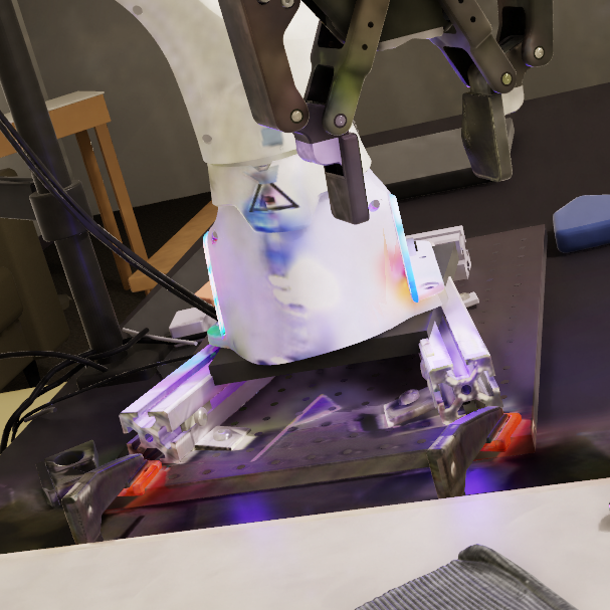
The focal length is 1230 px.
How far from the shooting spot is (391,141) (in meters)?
1.81

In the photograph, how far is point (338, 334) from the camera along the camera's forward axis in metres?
0.85

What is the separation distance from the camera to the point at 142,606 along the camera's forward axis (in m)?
0.67

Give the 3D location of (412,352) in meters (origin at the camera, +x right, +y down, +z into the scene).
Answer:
(0.075, 0.033, 0.856)

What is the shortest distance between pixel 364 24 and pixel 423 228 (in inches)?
33.51

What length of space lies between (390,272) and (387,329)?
40 millimetres

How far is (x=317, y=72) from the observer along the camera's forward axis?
1.650 feet

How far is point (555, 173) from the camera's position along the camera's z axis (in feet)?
4.59

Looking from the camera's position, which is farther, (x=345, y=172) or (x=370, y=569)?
(x=370, y=569)

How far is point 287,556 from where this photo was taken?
684 mm

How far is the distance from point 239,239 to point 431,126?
3.389 ft

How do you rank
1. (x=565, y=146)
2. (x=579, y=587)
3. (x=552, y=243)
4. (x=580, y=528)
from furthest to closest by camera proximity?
(x=565, y=146), (x=552, y=243), (x=580, y=528), (x=579, y=587)

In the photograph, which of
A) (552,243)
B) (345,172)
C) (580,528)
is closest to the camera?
(345,172)

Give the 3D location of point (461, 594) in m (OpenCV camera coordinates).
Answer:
(0.076, 0.140, 0.600)

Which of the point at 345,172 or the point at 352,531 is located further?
the point at 352,531

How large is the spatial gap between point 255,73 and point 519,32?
0.433 ft

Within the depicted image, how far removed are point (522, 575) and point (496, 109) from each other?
0.23 m

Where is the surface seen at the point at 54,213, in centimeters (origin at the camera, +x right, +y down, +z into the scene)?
(-21.7, -7.9, 106.9)

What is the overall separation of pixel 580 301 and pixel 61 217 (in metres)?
0.45

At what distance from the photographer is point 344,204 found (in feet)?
1.67

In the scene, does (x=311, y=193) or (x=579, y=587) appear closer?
(x=579, y=587)

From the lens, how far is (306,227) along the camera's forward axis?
0.84m

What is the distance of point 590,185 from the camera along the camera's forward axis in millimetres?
1314
